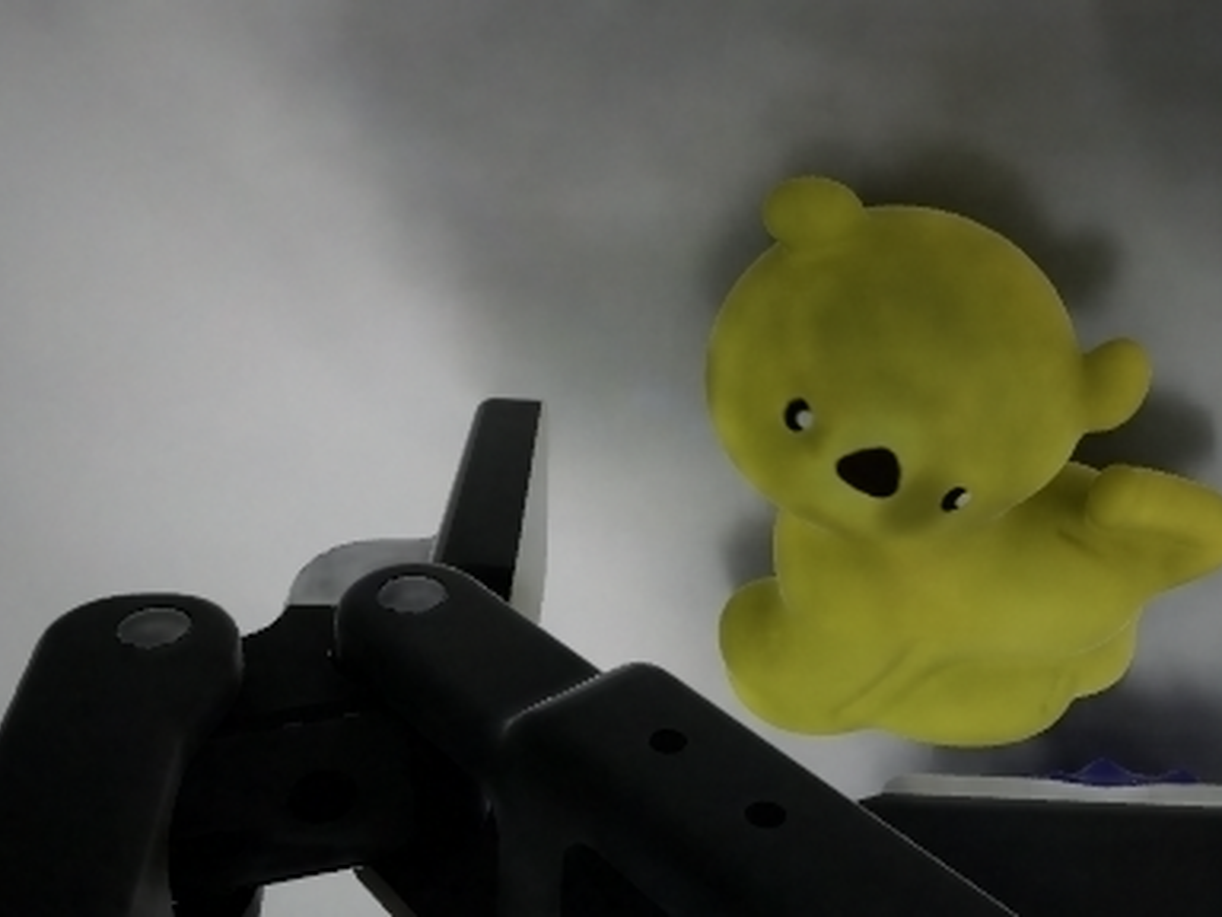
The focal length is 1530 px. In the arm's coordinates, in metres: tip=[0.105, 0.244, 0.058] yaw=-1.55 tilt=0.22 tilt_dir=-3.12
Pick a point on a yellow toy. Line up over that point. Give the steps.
Yellow toy: at (908, 536)
Going straight down, the gripper lands at: (921, 412)
Error right in the picture ≈ 0.002 m
Error up in the picture ≈ -0.022 m
Picture right, in the arm's axes = (cos(yaw), sin(yaw)) = (cos(-1.55), sin(-1.55)) = (0.021, -1.000)
Picture up, in the arm's axes = (-sin(yaw), cos(yaw)) = (1.000, 0.021)
Move = error right · picture right + error up · picture up = 0.002 · (0.021, -1.000) + (-0.022) · (1.000, 0.021) = (-0.022, -0.002) m
Target = tip + move = (0.105, 0.244) + (-0.022, -0.002) = (0.083, 0.242) m
Length of the move = √((-0.022)² + (-0.002)²) = 0.022 m
Lined up before the move (within 0.02 m)? 0.022 ≥ 0.02, so no
